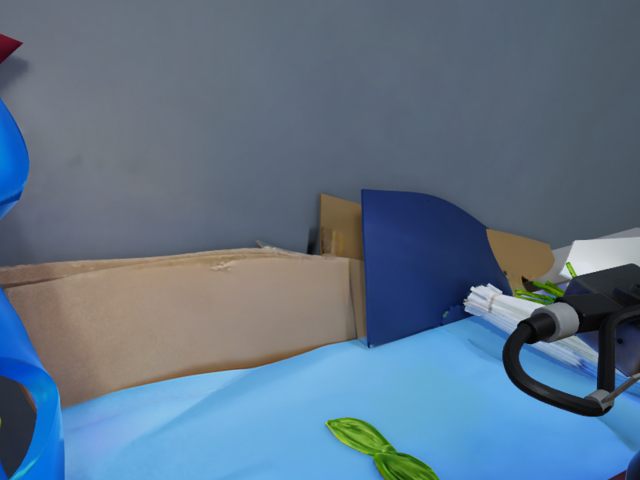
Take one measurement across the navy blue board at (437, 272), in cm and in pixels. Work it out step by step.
Actual size ≈ 19.1 cm
Edge pixels: (434, 196), (440, 326)
Size in pixels = √((440 − 434)² + (326 − 196)²) = 130 px
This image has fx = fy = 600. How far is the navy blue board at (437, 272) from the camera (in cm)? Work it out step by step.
Depth = focal length × actual size ÷ size in pixels = 600 × 19.1 ÷ 130 = 88.2 cm
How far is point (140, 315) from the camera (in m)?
0.626
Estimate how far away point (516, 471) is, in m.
0.589
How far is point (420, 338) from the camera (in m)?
0.805
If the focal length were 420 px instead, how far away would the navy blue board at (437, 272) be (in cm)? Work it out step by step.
Depth = focal length × actual size ÷ size in pixels = 420 × 19.1 ÷ 130 = 61.7 cm
